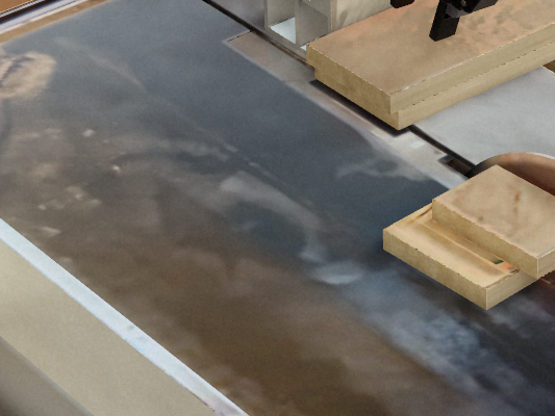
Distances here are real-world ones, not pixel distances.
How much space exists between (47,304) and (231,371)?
0.430 ft

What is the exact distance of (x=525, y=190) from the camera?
175.0cm

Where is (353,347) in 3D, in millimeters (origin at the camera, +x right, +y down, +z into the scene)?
(50, 92, 1663)

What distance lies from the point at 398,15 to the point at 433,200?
253mm

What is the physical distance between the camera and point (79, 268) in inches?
68.74

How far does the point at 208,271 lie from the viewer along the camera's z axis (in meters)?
1.739

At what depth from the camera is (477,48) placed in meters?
1.906

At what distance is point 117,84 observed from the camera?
194.7 cm

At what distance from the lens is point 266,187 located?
1.823 metres

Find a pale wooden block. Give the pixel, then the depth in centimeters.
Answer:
[471,268], 170.4 centimeters

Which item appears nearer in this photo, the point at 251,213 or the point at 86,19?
the point at 251,213

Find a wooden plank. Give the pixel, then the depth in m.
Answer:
[405, 118], 1.876 m

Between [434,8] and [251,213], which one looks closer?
[251,213]

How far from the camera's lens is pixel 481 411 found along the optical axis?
1605 mm

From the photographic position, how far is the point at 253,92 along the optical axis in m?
1.932

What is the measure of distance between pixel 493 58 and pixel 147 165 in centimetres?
27.5

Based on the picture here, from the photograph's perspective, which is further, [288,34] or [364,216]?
[288,34]

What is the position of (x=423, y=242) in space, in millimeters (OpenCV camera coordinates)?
(99, 24, 1731)

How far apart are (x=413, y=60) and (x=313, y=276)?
0.239 m
